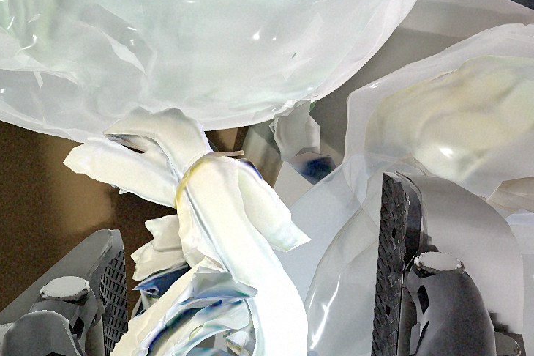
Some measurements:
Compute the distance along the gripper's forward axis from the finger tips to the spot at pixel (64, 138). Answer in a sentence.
In the gripper's forward direction, the gap from the tips to the spot at pixel (64, 138) measures 24.3 cm.

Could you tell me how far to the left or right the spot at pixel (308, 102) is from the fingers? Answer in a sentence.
With respect to the gripper tips, the lateral displacement of the spot at pixel (308, 102) is 3.4 cm right.

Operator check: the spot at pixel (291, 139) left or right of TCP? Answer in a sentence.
Relative to my fingers, the spot at pixel (291, 139) is on my right.

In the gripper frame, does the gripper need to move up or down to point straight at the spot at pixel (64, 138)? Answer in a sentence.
For pointing at the spot at pixel (64, 138), the required vertical shift in the gripper frame is down.

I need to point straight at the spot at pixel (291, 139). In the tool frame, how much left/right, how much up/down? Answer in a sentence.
The alignment correction needed for the spot at pixel (291, 139) in gripper coordinates is 2.2 cm right and 2.5 cm down.

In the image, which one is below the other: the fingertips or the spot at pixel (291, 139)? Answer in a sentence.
The fingertips appear below the spot at pixel (291, 139) in the image.

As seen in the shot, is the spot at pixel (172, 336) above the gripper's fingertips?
No.

